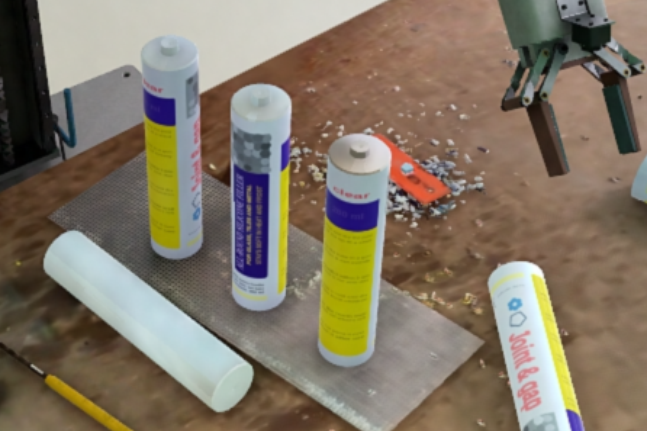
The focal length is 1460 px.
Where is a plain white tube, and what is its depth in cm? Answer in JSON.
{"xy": [179, 357], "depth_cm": 118.7}
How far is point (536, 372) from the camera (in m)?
1.153
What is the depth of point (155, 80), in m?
1.184
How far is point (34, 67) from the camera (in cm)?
190.3
